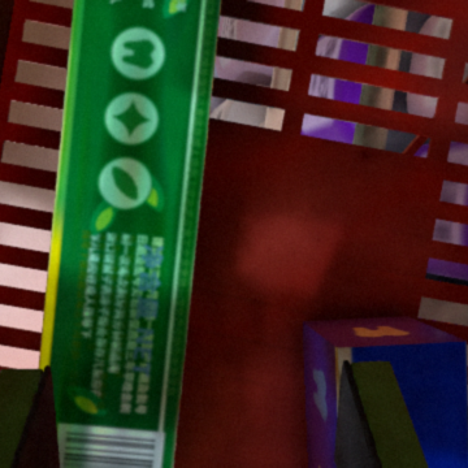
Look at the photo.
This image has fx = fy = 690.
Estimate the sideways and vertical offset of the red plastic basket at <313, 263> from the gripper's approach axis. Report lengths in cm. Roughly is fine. right by 5 cm, down by 2 cm
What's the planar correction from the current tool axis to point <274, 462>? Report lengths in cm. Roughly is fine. right by 3 cm, down by 9 cm
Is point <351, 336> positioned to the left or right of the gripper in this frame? right
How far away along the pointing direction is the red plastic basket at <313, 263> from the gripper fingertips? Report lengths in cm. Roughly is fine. about 12 cm
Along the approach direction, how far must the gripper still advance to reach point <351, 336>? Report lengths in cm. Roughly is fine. about 9 cm
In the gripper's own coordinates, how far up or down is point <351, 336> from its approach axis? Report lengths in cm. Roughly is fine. down by 3 cm
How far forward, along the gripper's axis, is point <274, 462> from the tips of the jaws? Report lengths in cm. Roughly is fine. about 10 cm
